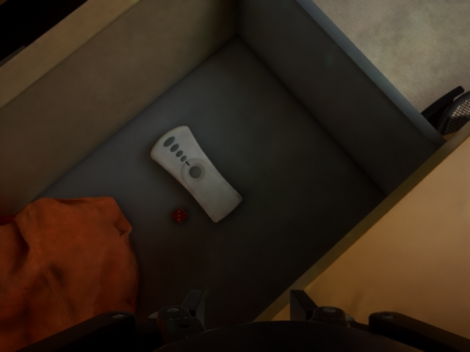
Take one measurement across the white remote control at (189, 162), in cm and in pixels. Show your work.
True span ≈ 13.0 cm
Edges: (163, 135), (234, 208)
Apparent span = √((234 - 163)² + (208 - 135)²) = 102 px
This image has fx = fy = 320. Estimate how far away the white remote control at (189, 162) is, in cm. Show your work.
Depth = focal length × true span / apparent span = 320 × 13.0 / 102 = 40.8 cm
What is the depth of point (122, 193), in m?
0.431
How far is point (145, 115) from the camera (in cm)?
44.4
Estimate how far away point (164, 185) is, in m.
0.433
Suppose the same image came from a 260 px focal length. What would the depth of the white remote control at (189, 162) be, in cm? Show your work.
Depth = focal length × true span / apparent span = 260 × 13.0 / 102 = 33.1 cm
